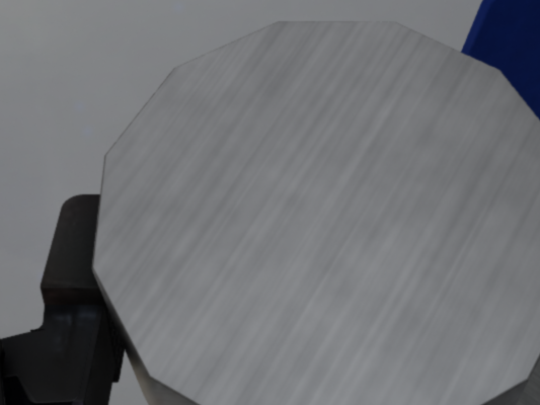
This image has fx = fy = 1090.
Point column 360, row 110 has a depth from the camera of 13.9 centimeters.
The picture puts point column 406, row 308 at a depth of 12.5 centimeters.
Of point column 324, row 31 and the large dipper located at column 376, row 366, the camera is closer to the large dipper located at column 376, row 366.
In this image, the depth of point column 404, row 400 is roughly 12.0 centimeters.
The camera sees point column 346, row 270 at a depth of 12.8 centimeters.
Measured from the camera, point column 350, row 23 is 14.5 centimeters away.
